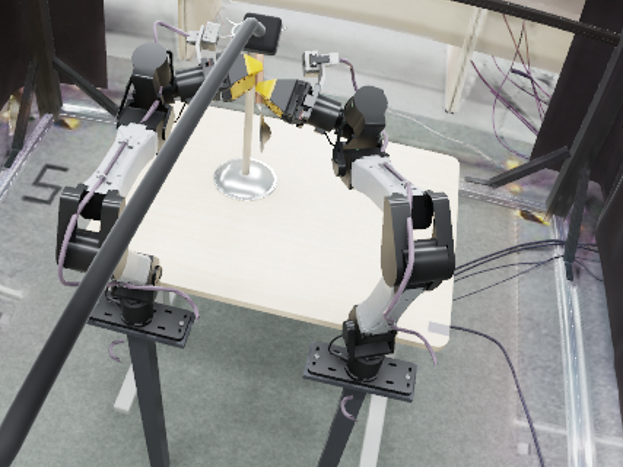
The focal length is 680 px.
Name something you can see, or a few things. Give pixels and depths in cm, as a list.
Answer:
- silver metal stand (228, 180): 155.9 cm

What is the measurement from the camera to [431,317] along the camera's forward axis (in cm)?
137.4

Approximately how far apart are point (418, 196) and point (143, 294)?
0.55m

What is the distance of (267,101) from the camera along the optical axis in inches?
45.56

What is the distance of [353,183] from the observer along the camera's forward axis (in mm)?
1106

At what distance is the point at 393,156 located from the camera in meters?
1.71

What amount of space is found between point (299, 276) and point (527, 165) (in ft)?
5.02

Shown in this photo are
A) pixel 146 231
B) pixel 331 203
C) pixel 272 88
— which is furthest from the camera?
pixel 331 203

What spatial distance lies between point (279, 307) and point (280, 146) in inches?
19.55

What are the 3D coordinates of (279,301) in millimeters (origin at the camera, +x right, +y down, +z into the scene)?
(-64, 135, 1354)

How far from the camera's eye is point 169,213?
1.48 meters

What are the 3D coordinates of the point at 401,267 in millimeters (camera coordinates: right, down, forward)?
(123, 46, 923)

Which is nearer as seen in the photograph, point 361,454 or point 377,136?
point 377,136

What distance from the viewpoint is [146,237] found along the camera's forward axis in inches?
56.24

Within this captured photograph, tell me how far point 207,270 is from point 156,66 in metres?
0.50

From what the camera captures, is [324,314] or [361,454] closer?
[324,314]

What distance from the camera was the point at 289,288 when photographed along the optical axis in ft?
4.53

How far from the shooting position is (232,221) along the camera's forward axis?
149.0 cm
